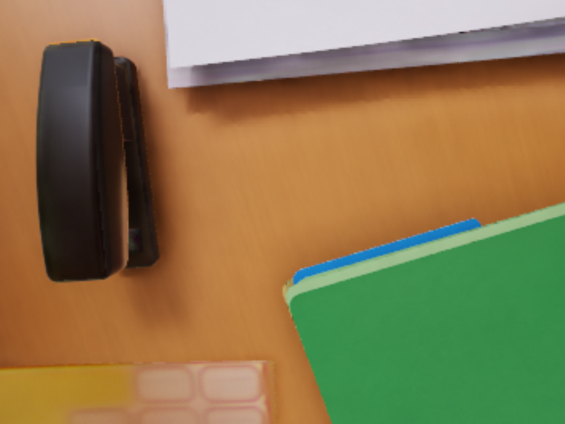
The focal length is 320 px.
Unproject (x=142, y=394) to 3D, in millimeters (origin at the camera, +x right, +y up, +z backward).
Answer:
(-92, -119, -220)

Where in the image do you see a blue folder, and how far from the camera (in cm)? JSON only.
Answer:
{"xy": [348, 259], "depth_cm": 16.6}

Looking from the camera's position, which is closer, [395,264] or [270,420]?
[395,264]

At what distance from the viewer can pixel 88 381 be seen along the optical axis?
0.222m

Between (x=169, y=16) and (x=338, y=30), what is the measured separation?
0.286 ft

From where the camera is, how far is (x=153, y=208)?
0.199 metres

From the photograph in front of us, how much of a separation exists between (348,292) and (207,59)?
0.138m

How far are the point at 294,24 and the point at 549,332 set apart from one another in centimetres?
20.8

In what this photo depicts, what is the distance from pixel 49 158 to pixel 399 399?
0.707ft

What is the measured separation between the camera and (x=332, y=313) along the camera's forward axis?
0.559 ft

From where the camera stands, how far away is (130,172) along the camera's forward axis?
7.48 inches

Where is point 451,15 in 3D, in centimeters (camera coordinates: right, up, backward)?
(8.3, 9.7, -15.2)

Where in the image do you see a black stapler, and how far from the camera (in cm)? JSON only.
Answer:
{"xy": [86, 218], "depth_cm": 15.0}

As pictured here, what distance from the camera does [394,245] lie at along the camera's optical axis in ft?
0.536

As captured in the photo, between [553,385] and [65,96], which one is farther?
[553,385]

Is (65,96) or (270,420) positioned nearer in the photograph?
(65,96)

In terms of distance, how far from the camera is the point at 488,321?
6.63 inches

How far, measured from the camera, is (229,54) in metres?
0.160

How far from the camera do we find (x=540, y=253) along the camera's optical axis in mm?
158
